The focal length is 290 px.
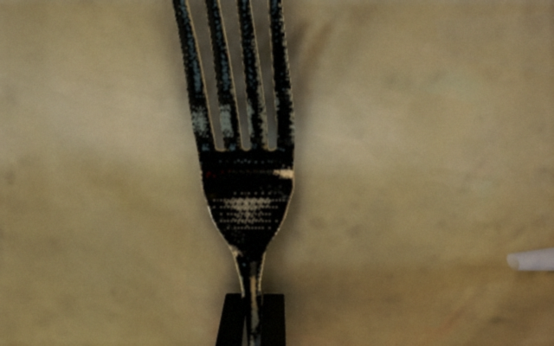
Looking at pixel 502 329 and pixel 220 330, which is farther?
pixel 502 329

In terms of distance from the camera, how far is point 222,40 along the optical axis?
0.176 ft

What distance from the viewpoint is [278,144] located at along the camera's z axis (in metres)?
0.07

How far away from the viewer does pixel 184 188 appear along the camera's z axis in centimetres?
8.3

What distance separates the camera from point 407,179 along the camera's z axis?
0.08 m

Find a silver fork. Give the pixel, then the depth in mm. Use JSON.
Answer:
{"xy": [238, 208], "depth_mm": 80}

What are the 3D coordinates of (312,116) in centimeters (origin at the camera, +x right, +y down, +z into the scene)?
(0.9, -1.4, 7.4)

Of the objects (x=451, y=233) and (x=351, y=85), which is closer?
(x=351, y=85)

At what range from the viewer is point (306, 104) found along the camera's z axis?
7.2 centimetres

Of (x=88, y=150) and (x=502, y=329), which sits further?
(x=502, y=329)

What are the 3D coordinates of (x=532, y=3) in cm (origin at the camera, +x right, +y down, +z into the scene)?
(5.5, -3.7, 6.3)

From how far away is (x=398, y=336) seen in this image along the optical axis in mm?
113

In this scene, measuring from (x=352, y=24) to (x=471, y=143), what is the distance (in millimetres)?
45

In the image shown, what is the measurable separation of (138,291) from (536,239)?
0.13 m

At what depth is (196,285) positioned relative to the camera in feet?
0.33

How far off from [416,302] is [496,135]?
6.4 cm

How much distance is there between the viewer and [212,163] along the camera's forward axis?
7.7 centimetres

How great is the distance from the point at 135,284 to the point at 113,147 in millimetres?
51
